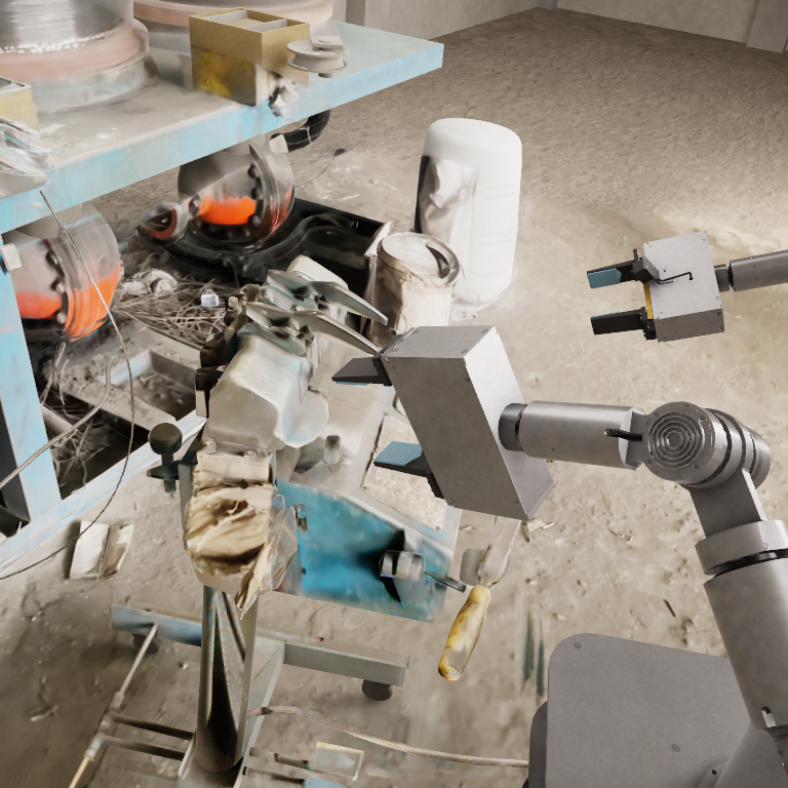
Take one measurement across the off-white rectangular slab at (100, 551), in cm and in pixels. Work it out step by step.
Physical size ~ 10.9 cm
Endpoints: (76, 546), (123, 557)
Size in the image = sqrt((123 - 76)**2 + (557 - 546)**2) = 48 px
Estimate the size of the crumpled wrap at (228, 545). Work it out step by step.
Physical size ~ 12.4 cm
Endpoints: (224, 591), (237, 461)
Size in the image = sqrt((237 - 224)**2 + (591 - 461)**2) = 131 px
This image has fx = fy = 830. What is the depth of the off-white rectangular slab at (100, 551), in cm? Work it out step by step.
Depth = focal length * physical size / size in the image = 830 * 10.9 / 48 = 188.5 cm
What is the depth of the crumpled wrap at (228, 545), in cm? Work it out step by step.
Depth = focal length * physical size / size in the image = 830 * 12.4 / 131 = 78.6 cm
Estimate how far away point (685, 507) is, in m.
2.175
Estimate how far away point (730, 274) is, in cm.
107.0
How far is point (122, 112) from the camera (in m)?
1.815
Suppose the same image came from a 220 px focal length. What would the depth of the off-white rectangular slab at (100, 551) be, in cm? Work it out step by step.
Depth = focal length * physical size / size in the image = 220 * 10.9 / 48 = 50.0 cm
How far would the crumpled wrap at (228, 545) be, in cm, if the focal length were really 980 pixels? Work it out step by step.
Depth = focal length * physical size / size in the image = 980 * 12.4 / 131 = 92.8 cm
